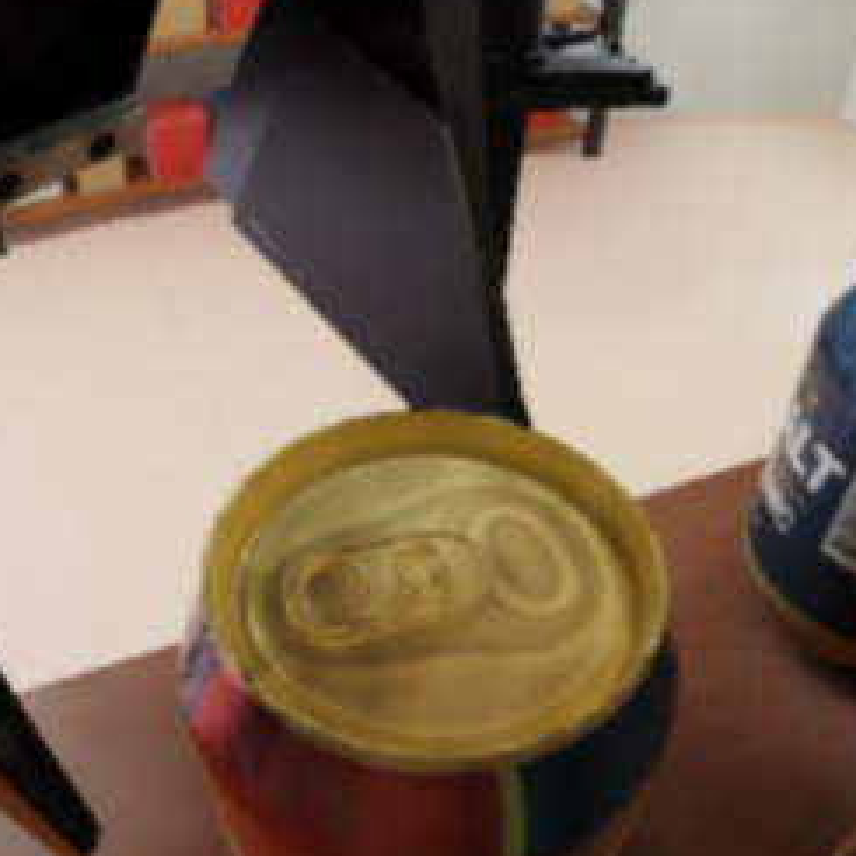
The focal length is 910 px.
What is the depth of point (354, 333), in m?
0.153
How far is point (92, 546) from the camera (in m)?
1.494
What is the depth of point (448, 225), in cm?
12.9
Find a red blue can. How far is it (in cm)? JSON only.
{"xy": [407, 791], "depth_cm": 8.8}
